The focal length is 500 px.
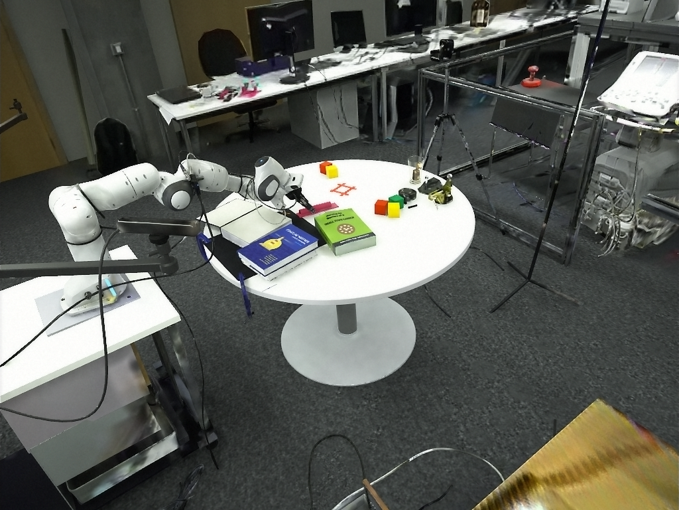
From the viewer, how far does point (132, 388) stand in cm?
176.1

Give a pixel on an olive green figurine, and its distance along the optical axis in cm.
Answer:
(441, 196), 223.4 cm

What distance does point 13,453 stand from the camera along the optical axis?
209.1 cm

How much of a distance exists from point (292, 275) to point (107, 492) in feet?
3.623

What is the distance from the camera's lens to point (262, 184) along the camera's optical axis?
2000 mm

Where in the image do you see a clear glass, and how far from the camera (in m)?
(414, 161), 2.420 m

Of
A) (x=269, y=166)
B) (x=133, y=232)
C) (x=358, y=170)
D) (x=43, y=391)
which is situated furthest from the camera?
(x=358, y=170)

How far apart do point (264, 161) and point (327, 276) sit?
54.8cm

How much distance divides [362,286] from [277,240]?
39.5 centimetres

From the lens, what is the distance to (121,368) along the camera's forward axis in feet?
5.571

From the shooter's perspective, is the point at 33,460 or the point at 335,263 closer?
the point at 335,263

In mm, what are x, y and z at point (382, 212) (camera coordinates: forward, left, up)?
(2187, -189, 189)

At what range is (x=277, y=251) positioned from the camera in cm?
187.4

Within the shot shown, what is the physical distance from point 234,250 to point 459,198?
103.9 centimetres

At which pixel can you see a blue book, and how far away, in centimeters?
(264,259), 183.4 centimeters

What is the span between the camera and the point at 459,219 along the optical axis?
2.124m

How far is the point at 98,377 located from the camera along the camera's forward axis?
5.450 ft

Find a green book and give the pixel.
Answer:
(357, 236)

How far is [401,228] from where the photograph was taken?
2.098m

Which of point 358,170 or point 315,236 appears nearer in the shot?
point 315,236

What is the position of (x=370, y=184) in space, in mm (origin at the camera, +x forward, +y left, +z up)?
(2456, -156, 350)
